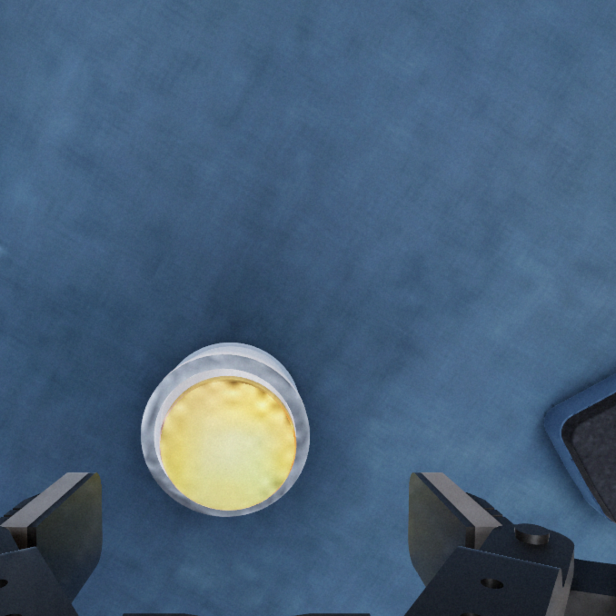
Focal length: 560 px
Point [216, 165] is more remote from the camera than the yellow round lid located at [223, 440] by 0.036 m.
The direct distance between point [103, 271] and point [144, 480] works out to 0.092 m.
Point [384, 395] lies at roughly 0.240 m from the camera.
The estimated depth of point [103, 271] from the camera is 0.226 m.
